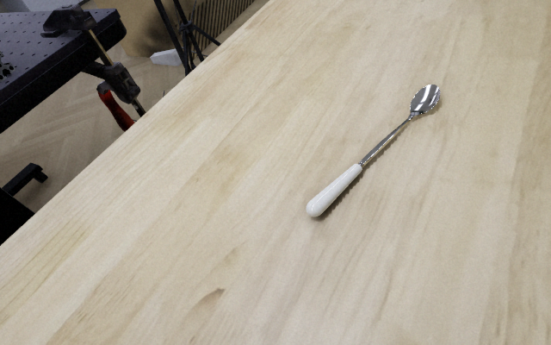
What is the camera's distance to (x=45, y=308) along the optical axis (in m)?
0.26

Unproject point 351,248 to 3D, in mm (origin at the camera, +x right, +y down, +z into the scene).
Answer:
(54, 54, 234)

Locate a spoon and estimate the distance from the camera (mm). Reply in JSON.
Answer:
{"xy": [325, 200], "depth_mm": 252}

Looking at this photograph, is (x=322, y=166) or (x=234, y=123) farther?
(x=234, y=123)

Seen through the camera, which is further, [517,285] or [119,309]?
[119,309]

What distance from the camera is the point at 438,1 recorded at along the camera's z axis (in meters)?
0.43

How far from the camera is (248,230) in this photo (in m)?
0.27

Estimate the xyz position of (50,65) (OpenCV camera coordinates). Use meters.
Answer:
(-0.300, -0.143, 0.438)

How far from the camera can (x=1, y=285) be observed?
0.945 ft

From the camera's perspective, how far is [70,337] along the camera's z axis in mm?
240

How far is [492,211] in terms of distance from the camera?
0.746ft

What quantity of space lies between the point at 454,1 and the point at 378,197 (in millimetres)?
328

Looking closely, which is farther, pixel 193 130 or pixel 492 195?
pixel 193 130

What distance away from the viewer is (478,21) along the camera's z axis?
0.38 metres

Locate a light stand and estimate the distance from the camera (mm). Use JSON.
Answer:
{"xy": [189, 27], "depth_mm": 1283}

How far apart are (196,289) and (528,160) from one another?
0.27 m

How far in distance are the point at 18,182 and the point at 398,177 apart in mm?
1667

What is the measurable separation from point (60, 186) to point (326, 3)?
4.748ft

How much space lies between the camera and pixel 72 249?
0.970 ft
